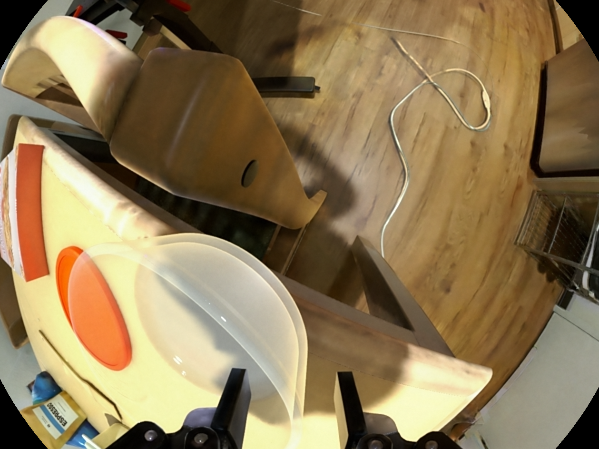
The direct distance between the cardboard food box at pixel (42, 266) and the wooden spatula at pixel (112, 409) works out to 0.261 m.
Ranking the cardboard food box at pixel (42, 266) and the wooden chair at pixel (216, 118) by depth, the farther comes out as the cardboard food box.
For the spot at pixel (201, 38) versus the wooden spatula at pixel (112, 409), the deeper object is the spot at pixel (201, 38).
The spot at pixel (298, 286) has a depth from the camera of 0.222 m.
